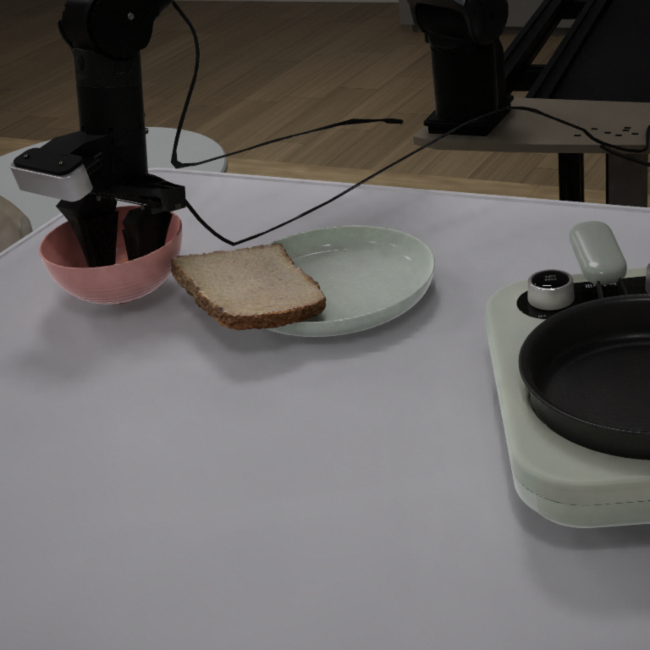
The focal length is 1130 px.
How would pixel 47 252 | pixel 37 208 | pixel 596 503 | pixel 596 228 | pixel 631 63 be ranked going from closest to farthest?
pixel 596 503
pixel 596 228
pixel 47 252
pixel 631 63
pixel 37 208

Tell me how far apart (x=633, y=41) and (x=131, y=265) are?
3.119 ft

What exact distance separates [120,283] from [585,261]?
406mm

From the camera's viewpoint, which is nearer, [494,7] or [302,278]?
[302,278]

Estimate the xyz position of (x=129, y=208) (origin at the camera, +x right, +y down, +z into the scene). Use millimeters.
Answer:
(-187, -111, 1078)

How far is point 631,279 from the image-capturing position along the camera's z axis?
0.83 m

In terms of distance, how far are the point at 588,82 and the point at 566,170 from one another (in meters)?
0.16

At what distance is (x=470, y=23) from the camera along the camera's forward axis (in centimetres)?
121.0

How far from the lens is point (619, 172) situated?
1405mm

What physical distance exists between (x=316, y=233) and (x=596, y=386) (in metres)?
0.40

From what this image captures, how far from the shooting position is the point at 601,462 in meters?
0.65

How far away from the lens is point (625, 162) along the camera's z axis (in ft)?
4.57

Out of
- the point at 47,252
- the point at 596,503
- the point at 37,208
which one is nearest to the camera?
the point at 596,503

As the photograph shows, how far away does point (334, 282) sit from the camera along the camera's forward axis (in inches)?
39.69

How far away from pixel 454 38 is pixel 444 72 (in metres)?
0.04

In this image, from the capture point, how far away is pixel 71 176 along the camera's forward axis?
0.92 m

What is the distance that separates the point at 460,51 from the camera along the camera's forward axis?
124.5cm

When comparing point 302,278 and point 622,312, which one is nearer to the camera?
point 622,312

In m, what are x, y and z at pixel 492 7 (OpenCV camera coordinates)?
(0.181, -0.344, 1.220)

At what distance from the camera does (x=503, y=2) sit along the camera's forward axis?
1228mm

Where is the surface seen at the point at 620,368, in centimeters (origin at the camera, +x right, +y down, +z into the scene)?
(19.7, 2.9, 75.1)

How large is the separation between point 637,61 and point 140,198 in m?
0.83
